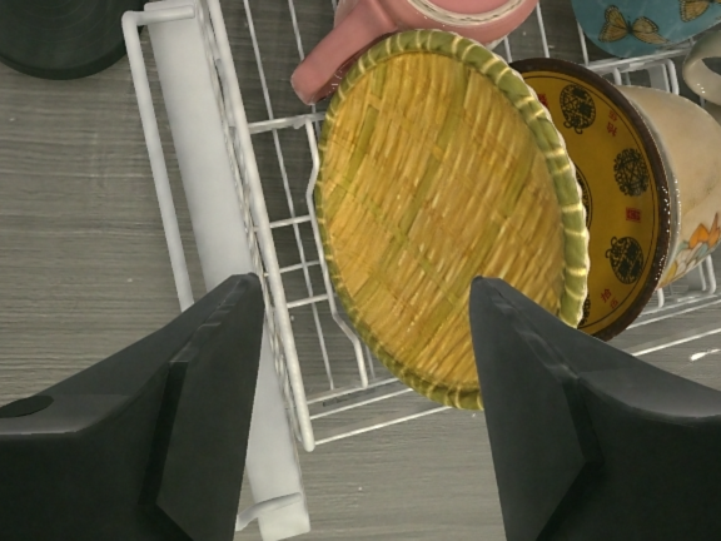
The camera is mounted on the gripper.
(1) please estimate depth for the white dish rack at pixel (230, 246)
Solution: From the viewpoint of this photo, the white dish rack at pixel (230, 246) is 18.7 cm away.
(2) Is point (536, 172) set back farther from the camera than point (149, 264)? (yes/no)
Solution: no
(3) Is point (317, 200) or point (566, 28) the nearer one?
Solution: In the depth comparison of point (317, 200) and point (566, 28), the closer one is point (317, 200).
(4) What depth does the camera see point (622, 115) at?
Solution: The distance from the camera to point (622, 115) is 29.4 cm.
(5) what depth is point (205, 119) at
Solution: From the lens, point (205, 119) is about 18.6 cm away.
(6) If I'm looking through this camera, how far away is point (85, 211)?
Solution: In this image, the depth of point (85, 211) is roughly 42.2 cm.
